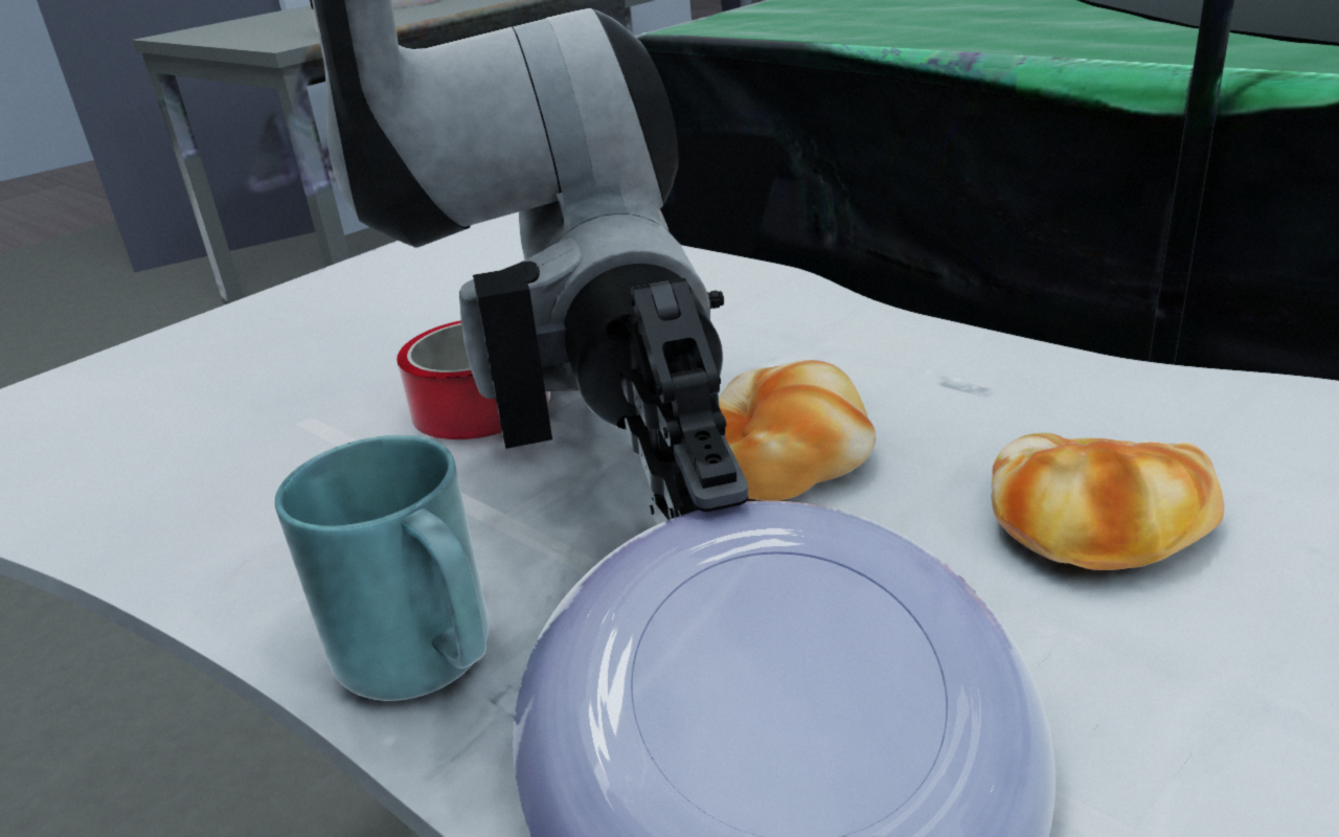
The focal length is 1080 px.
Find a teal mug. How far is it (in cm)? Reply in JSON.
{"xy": [400, 628], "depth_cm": 45.6}
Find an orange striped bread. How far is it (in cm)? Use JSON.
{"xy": [1088, 515], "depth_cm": 49.2}
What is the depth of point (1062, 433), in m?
0.627
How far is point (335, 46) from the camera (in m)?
0.503
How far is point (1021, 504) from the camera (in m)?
0.513
